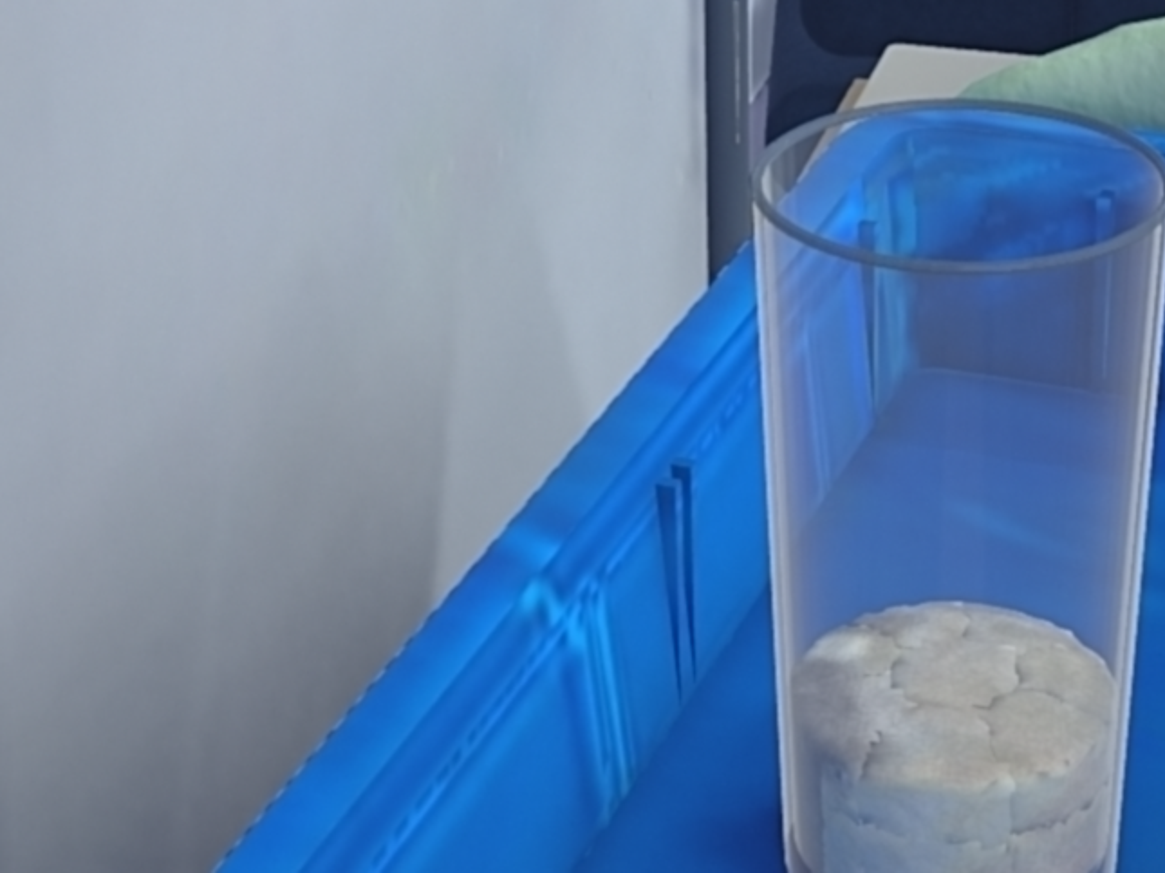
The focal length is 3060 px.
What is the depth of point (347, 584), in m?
0.852
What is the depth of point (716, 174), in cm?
134.5
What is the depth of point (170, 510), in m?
0.710
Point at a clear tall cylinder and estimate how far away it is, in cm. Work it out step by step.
Location: (947, 624)
Endpoints: (768, 485), (1148, 485)
Size in pixels = 1148 - 768 = 380 px
True size ~ 6.1 cm
Distance = focal length * true size / size in pixels = 3060 * 6.1 / 380 = 49.1 cm
